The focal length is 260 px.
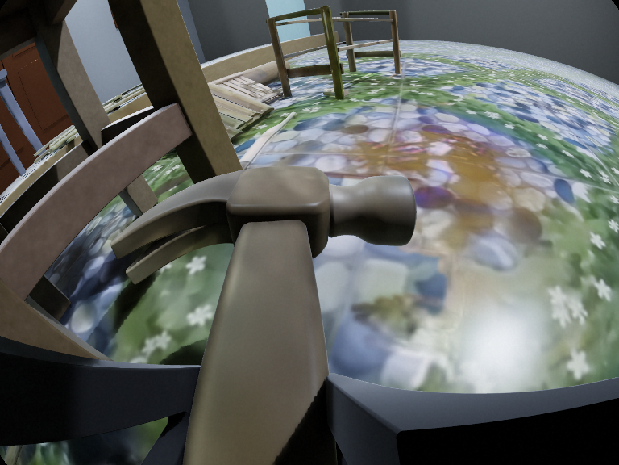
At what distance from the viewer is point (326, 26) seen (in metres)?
0.43

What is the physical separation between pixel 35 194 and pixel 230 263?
1.026 feet

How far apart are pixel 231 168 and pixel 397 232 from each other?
18.0 cm

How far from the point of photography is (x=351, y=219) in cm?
9.9

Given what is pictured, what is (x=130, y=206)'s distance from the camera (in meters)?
0.32

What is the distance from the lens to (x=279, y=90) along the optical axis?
65.5 cm

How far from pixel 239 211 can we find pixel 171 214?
1.19 inches

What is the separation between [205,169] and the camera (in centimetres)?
20.9

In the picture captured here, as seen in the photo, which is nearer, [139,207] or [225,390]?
[225,390]

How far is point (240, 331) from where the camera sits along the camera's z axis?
0.06 m

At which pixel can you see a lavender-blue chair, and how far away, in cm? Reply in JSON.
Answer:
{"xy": [37, 144], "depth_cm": 59.3}

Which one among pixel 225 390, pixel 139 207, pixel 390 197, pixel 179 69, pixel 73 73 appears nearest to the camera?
pixel 225 390

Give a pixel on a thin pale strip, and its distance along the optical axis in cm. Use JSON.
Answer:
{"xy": [255, 148], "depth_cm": 40.1}

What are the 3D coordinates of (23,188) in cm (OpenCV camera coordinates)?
(-73.6, -11.3, 37.9)

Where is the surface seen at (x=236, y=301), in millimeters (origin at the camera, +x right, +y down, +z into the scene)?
(-19, 18, 64)

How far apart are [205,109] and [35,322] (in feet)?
0.64

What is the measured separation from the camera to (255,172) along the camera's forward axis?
0.356ft

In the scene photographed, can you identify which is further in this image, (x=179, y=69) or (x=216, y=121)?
(x=216, y=121)

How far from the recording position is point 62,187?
0.323ft
